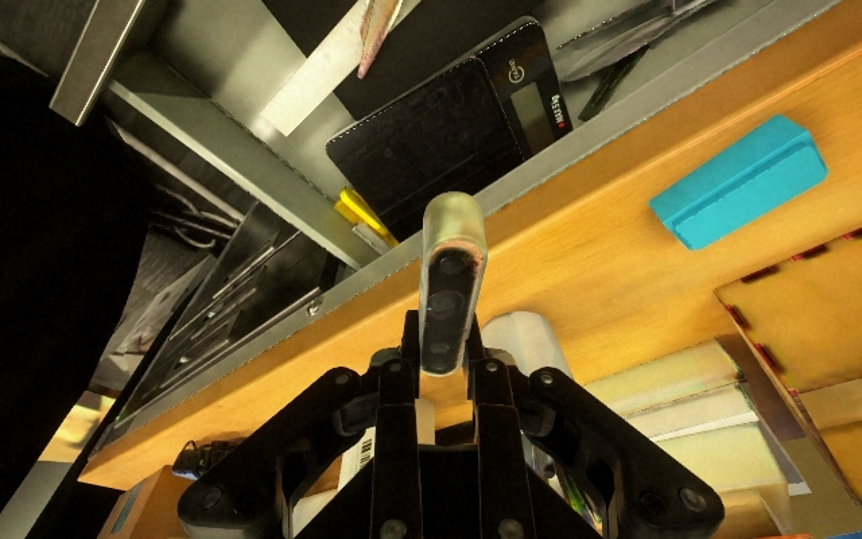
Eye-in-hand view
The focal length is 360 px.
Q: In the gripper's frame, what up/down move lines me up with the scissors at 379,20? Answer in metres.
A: 0.148 up
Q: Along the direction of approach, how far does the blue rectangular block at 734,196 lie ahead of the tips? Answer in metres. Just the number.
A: 0.023
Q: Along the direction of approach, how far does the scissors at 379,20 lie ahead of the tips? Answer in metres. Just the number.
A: 0.141
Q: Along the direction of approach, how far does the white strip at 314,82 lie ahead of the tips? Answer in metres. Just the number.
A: 0.161
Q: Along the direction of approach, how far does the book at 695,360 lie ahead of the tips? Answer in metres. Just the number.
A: 0.089
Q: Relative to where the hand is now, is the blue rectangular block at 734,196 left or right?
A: right
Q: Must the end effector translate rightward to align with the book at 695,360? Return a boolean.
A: True
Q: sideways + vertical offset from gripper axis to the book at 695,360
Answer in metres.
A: 0.215 to the right, then 0.095 down
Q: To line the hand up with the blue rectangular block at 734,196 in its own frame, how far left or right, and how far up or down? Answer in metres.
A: 0.141 to the right, then 0.059 up
